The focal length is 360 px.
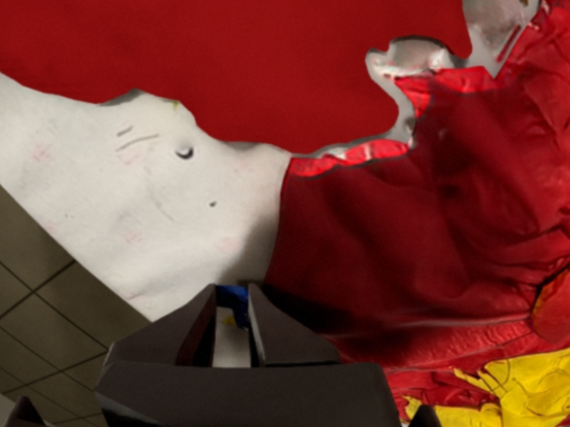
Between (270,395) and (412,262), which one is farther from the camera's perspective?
(412,262)

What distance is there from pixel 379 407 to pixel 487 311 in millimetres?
108

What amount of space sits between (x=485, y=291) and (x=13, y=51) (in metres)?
0.223

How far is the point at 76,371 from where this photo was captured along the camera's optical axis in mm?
1539

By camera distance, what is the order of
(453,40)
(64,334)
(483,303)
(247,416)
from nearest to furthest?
(247,416)
(453,40)
(483,303)
(64,334)

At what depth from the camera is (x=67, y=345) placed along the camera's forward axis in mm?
1408

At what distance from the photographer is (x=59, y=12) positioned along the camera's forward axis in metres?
0.096

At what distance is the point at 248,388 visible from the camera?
2.98 inches

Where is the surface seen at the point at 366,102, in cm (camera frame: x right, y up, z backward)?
(3.3, 4.4, -13.6)

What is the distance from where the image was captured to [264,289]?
17.0 centimetres

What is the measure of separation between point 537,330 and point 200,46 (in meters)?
0.205

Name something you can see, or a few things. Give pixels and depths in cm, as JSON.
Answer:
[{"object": "small blue fabric scrap", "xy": [227, 298], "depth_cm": 15.9}, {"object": "small red fabric scrap", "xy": [566, 298], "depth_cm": 13.3}]

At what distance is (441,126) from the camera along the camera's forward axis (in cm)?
14.5

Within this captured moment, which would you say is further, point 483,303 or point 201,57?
point 483,303

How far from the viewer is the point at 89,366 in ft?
4.958

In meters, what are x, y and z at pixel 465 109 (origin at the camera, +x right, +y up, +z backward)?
(0.077, 0.043, -0.137)

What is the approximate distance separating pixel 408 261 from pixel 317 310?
0.045 m

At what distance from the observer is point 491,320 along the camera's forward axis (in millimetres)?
155
